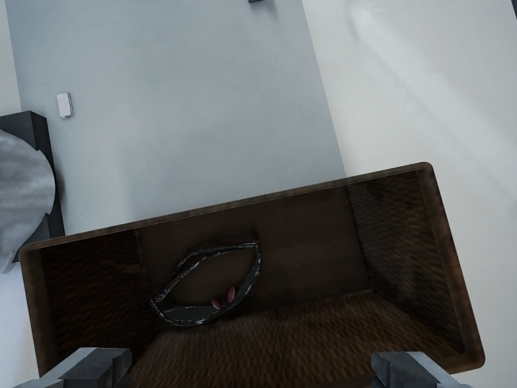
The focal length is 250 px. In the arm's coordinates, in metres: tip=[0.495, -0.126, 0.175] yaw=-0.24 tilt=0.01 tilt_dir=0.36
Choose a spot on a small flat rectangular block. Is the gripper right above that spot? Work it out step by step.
Small flat rectangular block: pixel (66, 99)
Going straight down, the gripper lands at: (254, 255)
Offset right in the picture ≈ -0.240 m
Offset up in the picture ≈ 0.189 m
Picture right, in the arm's axes = (cos(yaw), sin(yaw)) = (cos(-0.24), sin(-0.24)) = (0.971, -0.238)
Picture up, in the arm's axes = (-sin(yaw), cos(yaw)) = (0.238, 0.971)
Move = offset right × picture right + offset up × picture up = -0.240 × (0.971, -0.238) + 0.189 × (0.238, 0.971) = (-0.188, 0.241) m
New position = tip + move = (0.495, -0.126) + (-0.188, 0.241) = (0.307, 0.115) m
Distance to move = √((-0.188)² + 0.241²) = 0.306 m
Lined up (within 0.02 m)? 0.306 ≥ 0.02, so no
